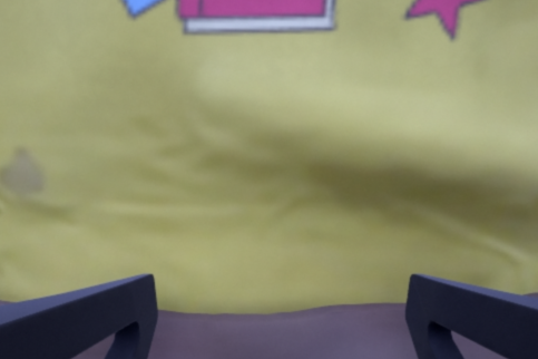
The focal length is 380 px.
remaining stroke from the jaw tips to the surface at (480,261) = 1.4 in.
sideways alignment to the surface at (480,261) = Right: 3.0 in.
